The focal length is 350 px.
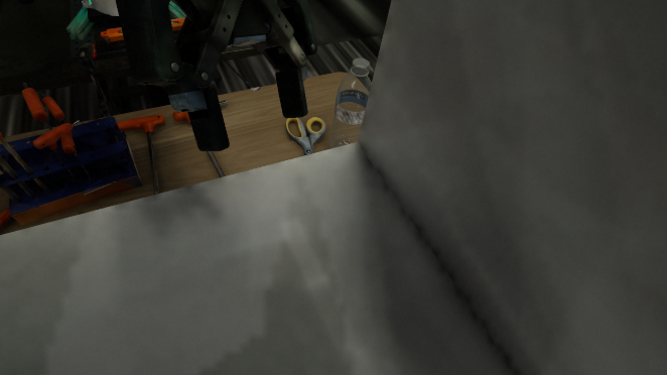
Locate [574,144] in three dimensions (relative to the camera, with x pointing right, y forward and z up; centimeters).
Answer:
(9.1, 13.8, 1.6)

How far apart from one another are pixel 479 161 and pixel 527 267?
5.6 cm

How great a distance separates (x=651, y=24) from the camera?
0.353 ft

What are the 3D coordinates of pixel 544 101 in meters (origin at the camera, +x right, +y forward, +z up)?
(0.083, 0.143, 0.034)

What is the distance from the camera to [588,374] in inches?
6.36

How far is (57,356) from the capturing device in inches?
6.97

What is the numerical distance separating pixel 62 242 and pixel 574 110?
281 millimetres

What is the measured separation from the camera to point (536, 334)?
0.597 feet

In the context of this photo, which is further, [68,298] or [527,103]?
[68,298]

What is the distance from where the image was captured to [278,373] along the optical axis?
187 millimetres

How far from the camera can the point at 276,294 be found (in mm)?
212

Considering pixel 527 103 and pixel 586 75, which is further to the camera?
pixel 527 103

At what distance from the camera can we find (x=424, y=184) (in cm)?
23.1

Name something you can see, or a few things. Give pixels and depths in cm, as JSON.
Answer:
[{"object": "scissors", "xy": [313, 137], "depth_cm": 73.4}]

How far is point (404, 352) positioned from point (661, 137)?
0.153 metres

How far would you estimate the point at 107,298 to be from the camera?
19.8 cm

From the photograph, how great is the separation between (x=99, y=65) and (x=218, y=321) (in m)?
0.735

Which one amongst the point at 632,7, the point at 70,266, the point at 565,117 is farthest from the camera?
the point at 70,266
